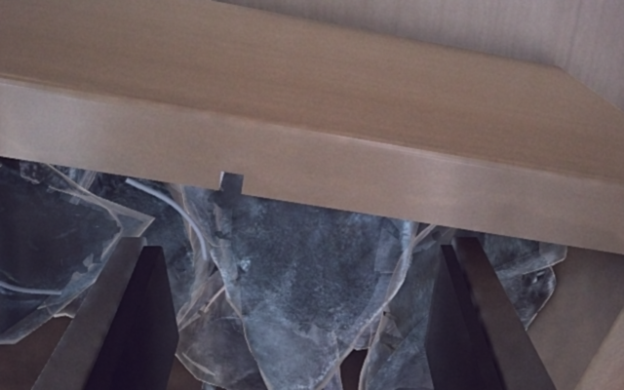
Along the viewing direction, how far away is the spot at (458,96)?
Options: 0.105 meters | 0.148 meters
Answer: 0.105 meters
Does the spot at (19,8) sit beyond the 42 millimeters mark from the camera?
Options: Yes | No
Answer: Yes
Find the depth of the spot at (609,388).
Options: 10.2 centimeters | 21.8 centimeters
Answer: 10.2 centimeters
